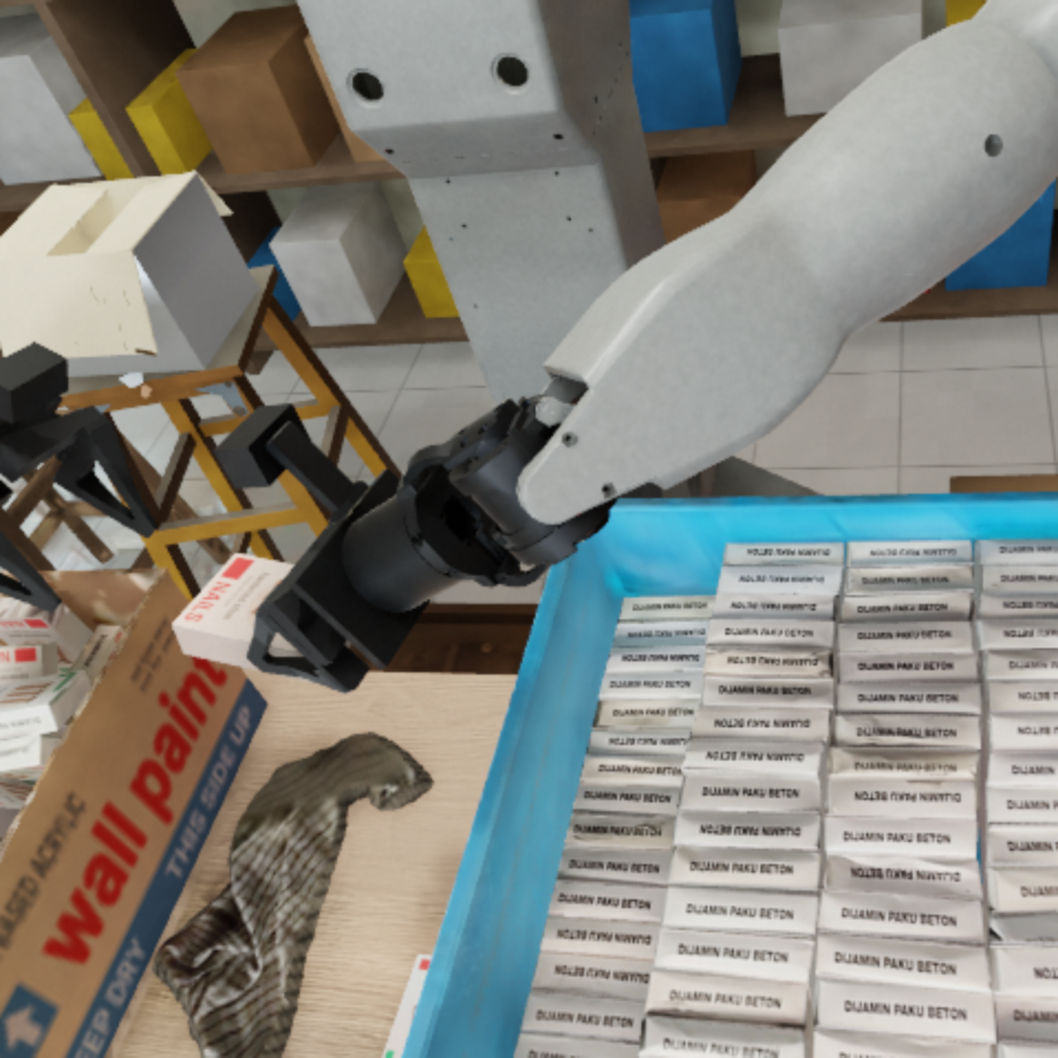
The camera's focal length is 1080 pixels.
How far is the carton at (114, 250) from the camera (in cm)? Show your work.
Real size ≈ 28.7 cm
Edge pixels: (107, 180), (128, 374)
Size in pixels = √((128 − 107)² + (374 − 180)²) = 195 px
Depth = focal length × real size / size in pixels = 1080 × 28.7 / 195 = 159.0 cm
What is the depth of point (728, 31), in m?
2.28
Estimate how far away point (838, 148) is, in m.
0.52
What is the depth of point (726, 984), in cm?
62.1
